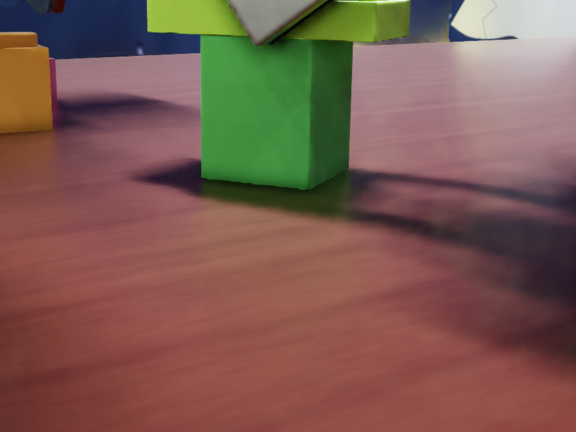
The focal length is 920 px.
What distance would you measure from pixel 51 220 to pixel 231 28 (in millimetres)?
69

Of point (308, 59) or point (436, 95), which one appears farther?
point (436, 95)

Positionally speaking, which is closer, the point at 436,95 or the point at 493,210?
the point at 493,210

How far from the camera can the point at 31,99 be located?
321 millimetres

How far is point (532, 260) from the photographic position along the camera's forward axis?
0.184 m

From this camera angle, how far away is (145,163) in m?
0.272

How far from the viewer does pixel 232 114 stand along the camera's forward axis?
0.243 meters

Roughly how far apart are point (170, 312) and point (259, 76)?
100mm

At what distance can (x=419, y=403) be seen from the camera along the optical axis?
122 mm

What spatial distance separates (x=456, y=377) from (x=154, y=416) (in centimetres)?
4.3

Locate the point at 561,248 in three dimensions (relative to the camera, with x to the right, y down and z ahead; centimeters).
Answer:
(5.7, 0.7, 19.2)

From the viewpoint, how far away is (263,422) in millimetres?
116

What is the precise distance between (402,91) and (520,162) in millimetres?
175

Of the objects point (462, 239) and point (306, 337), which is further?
point (462, 239)

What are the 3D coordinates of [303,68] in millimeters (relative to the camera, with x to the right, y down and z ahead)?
(4, -37, 233)

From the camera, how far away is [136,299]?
0.523 ft

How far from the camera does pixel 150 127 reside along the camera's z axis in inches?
13.24
